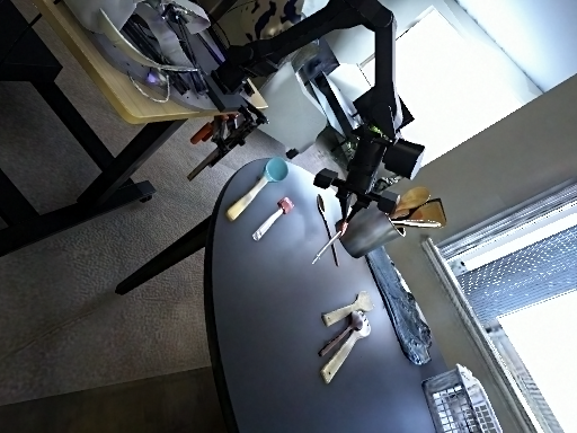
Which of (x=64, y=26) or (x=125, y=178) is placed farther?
(x=125, y=178)

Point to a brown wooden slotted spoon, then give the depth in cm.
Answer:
[413,222], 88.7 cm

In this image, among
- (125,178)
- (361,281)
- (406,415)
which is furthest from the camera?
(125,178)

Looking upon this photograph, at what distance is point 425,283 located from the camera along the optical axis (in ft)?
5.094

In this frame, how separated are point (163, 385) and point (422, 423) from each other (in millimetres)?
827

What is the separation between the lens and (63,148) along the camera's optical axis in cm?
130.7

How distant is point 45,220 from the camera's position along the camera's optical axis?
3.328ft

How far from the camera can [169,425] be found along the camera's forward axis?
108.3 cm

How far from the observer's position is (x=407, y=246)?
64.48 inches

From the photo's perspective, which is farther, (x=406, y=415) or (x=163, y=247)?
(x=163, y=247)

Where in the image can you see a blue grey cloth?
(416,329)

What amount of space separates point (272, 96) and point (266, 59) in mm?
1820

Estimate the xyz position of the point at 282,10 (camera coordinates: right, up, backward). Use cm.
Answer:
(-3.9, 129.9, -209.5)

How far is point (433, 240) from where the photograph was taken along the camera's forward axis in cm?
157.3

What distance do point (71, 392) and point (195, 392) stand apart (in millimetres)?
421

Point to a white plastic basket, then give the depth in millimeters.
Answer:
(471, 396), 958 millimeters

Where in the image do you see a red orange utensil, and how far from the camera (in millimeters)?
(343,227), 747 millimeters

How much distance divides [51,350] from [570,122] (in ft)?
6.645

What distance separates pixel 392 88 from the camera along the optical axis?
641mm

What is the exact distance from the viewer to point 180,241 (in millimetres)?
1015

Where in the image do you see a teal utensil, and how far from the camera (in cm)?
(272, 169), 82.1 cm

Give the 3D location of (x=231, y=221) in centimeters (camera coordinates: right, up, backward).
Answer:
(-10.3, -0.9, -60.0)
